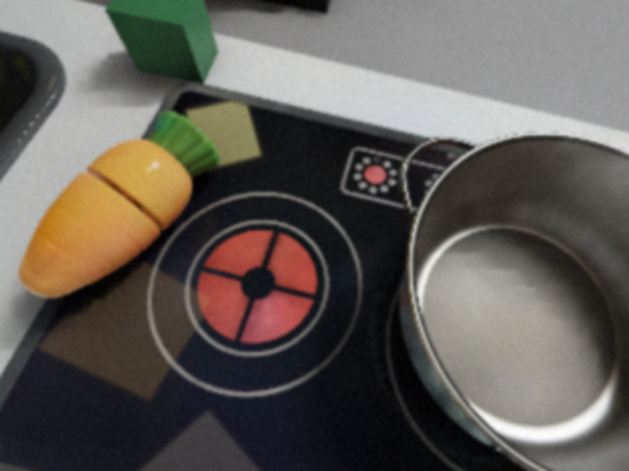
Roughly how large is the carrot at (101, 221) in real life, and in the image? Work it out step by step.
Physical size ≈ 8.5 cm
Endpoints: (31, 292), (197, 127)
Apparent size = √((197 - 31)² + (292 - 127)²) = 234 px
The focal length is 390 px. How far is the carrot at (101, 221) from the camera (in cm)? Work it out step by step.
Depth = focal length · physical size / apparent size = 390 · 8.5 / 234 = 14.2 cm
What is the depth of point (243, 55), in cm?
23.3
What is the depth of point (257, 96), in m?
0.221
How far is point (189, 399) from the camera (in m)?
0.151
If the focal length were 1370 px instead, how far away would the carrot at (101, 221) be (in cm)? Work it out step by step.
Depth = focal length · physical size / apparent size = 1370 · 8.5 / 234 = 49.8 cm
